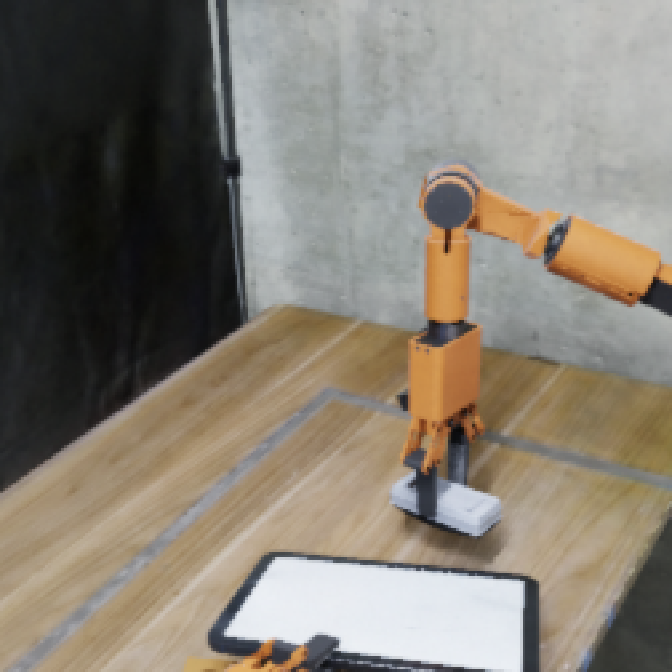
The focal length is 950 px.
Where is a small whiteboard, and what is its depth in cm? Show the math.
Pixel: (492, 630)
Edge pixels: (227, 604), (538, 635)
Span in the image = sqrt((538 - 227)^2 + (635 - 604)^2) = 313 px
Real span ≈ 27.8 cm
Distance from the camera = focal length * real span / span in the image = 950 * 27.8 / 313 = 84.4 cm
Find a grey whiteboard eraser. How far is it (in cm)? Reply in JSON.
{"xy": [452, 502], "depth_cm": 101.1}
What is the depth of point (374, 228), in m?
1.51
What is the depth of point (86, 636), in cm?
101.4
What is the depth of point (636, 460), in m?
1.17
